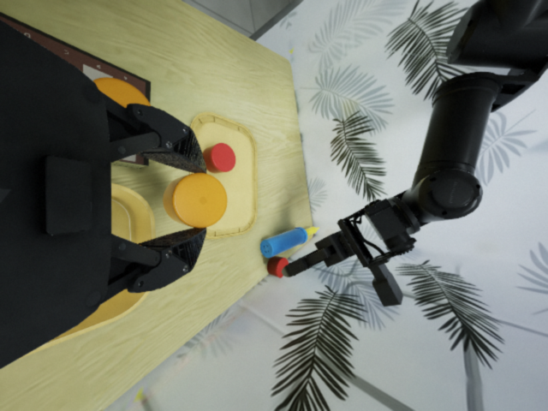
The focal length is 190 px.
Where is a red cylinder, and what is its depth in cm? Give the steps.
Location: (218, 152)
Endpoints: (215, 144), (223, 172)
Span in the image = √((223 - 215)² + (172 - 144)²) = 29 px
Real span ≈ 5.2 cm
Depth = focal length · real span / span in the image = 190 · 5.2 / 29 = 34.1 cm
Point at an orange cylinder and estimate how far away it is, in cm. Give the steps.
Location: (207, 205)
Endpoints: (195, 172), (195, 227)
Span in the image = 227 - 172 = 55 px
Real span ≈ 5.2 cm
Depth = focal length · real span / span in the image = 190 · 5.2 / 55 = 18.0 cm
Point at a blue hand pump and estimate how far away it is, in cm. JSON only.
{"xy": [294, 235], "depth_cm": 53.3}
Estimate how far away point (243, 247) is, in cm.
44.9
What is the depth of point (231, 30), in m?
0.42
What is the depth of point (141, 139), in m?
0.10
